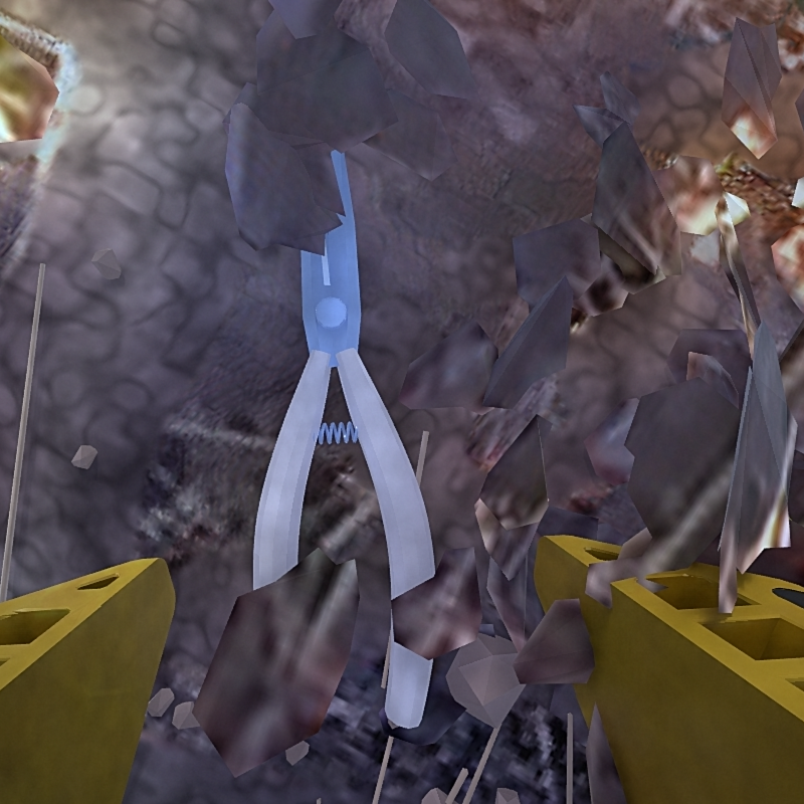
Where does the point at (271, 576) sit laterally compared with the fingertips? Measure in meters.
left by 0.020 metres

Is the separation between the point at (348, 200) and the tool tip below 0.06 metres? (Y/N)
N

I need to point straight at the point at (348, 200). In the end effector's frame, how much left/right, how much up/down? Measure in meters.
right by 0.001 metres, up by 0.073 metres

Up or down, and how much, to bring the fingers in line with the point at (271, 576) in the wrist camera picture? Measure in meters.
down by 0.016 metres

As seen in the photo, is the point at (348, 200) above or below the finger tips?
above

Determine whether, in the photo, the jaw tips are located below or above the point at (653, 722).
above

